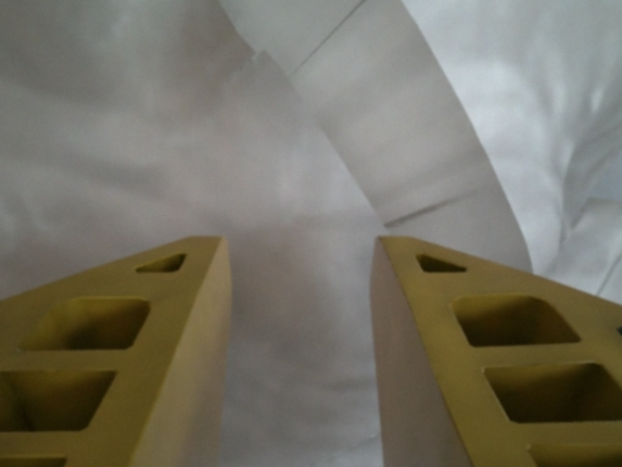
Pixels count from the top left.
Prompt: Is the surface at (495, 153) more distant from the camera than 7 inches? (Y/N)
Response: N.

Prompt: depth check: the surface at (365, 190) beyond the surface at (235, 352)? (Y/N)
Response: Y.

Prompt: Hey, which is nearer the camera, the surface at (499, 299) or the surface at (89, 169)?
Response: The nearer one is the surface at (499, 299).

